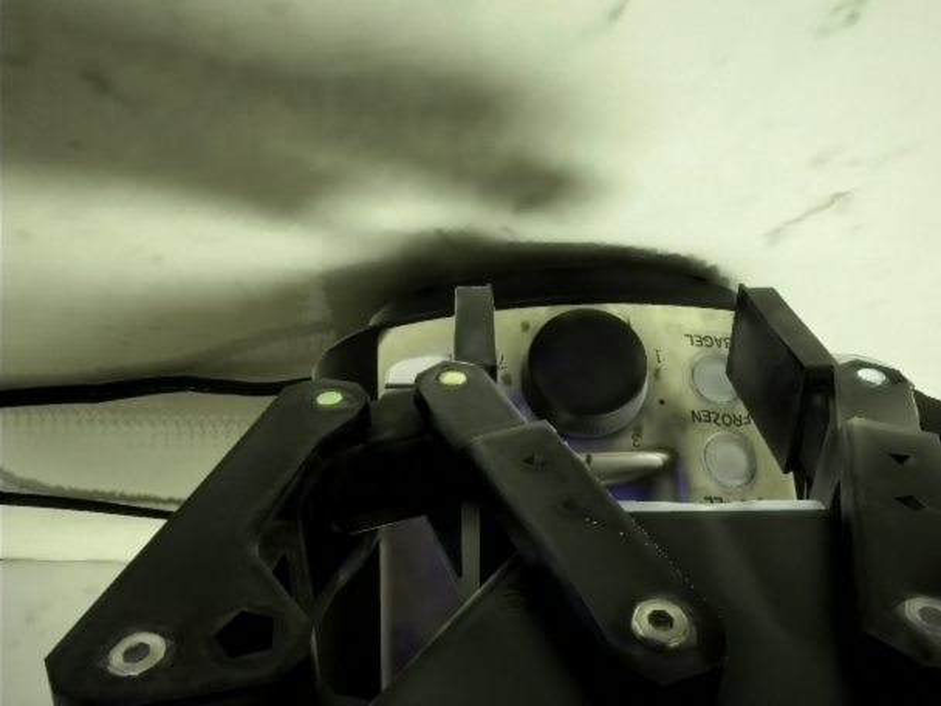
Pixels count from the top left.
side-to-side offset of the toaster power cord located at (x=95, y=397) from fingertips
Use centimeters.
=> 16.5 to the left
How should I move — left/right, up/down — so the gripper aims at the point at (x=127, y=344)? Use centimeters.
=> 14.2 to the left, 4.1 down
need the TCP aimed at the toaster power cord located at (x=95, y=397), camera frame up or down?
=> down
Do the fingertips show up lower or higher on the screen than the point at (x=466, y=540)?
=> higher
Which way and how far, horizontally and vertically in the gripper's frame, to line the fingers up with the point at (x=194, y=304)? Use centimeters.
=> 11.2 to the left, 2.1 down
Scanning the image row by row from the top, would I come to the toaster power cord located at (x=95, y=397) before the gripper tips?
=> no
